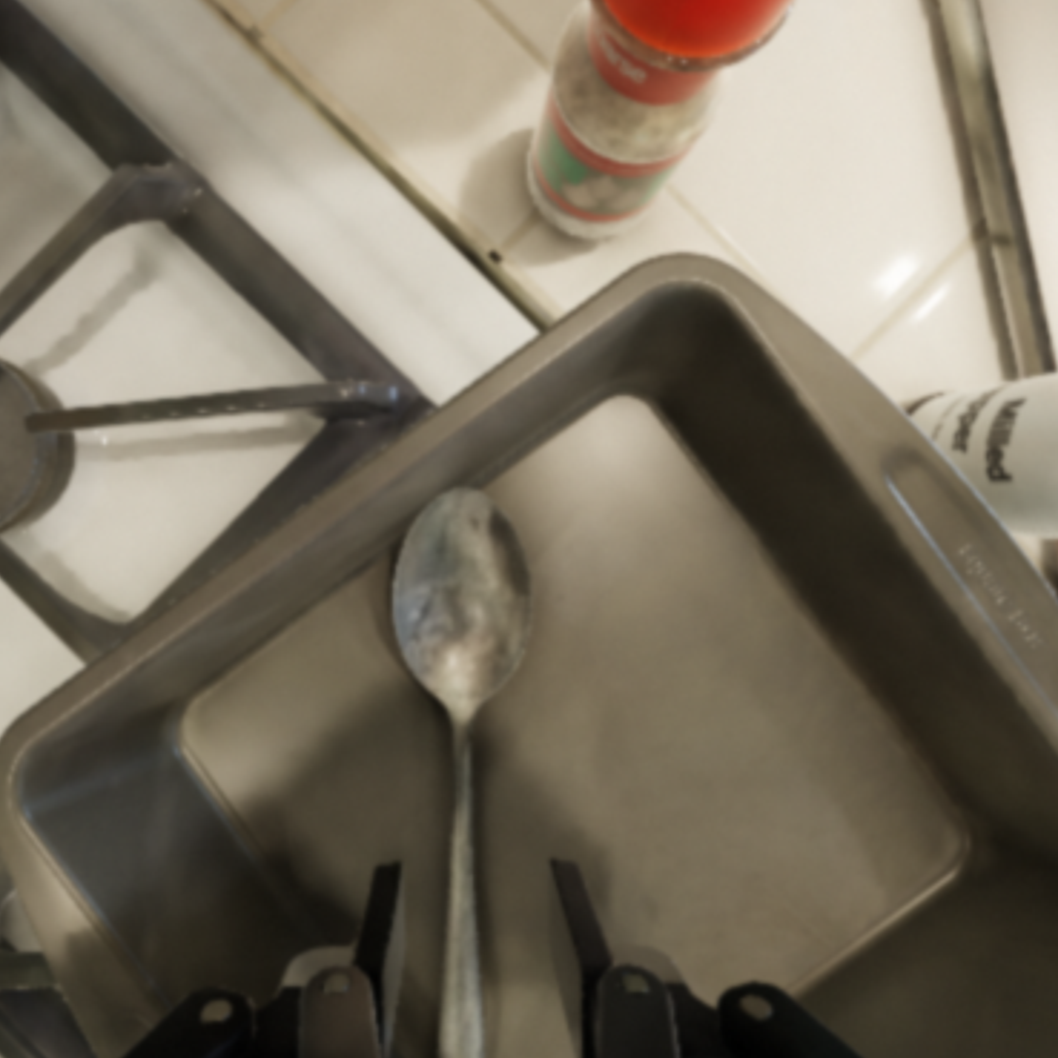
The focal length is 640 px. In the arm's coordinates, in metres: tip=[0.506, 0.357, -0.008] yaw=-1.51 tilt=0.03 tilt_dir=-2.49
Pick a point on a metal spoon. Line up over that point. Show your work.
Metal spoon: pixel (457, 592)
Going straight down, the gripper lands at: (471, 832)
Gap right in the picture ≈ -0.004 m
Gap up in the picture ≈ 0.069 m
Picture right, in the arm's axes = (cos(yaw), sin(yaw)) = (cos(-1.51), sin(-1.51)) = (0.061, -0.998)
Picture up, in the arm's axes = (-sin(yaw), cos(yaw)) = (0.998, 0.061)
Move = gap right × picture right + gap up × picture up = -0.004 × (0.061, -0.998) + 0.069 × (0.998, 0.061) = (0.069, 0.008) m
New position = tip + move = (0.506, 0.357) + (0.069, 0.008) = (0.575, 0.365) m
Length of the move = √(0.069² + 0.008²) = 0.069 m
Lined up to begin with (within 0.02 m)? 0.069 ≥ 0.02, so no
